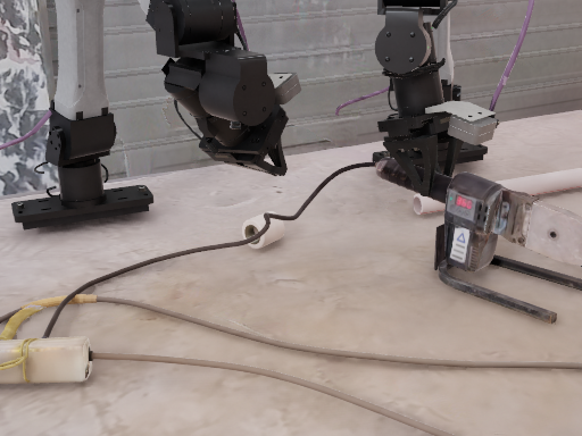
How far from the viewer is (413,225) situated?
1.110 meters

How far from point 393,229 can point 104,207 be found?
422 millimetres

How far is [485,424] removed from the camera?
0.664 meters

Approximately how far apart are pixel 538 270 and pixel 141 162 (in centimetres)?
95.8

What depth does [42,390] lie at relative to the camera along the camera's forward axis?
0.729m

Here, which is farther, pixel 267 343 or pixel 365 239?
pixel 365 239

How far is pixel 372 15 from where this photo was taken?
1.797 m

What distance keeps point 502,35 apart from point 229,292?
4.520 feet

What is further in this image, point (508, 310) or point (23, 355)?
point (508, 310)

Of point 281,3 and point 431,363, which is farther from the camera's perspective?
point 281,3

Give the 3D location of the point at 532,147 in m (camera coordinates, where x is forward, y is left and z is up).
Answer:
(1.487, -0.470, 0.138)

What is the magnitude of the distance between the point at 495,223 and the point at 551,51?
137.3 centimetres

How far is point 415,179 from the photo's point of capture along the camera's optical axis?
0.941 metres

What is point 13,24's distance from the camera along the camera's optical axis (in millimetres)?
1401

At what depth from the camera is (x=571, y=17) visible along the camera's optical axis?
210.0 centimetres

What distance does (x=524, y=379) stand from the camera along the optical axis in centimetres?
72.7

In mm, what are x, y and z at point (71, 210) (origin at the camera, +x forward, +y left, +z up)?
(1097, 316, 11)

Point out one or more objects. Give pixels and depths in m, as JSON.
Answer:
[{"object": "cream power strip", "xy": [46, 360], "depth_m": 0.727}, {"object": "long cable", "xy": [433, 362], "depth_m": 0.747}]
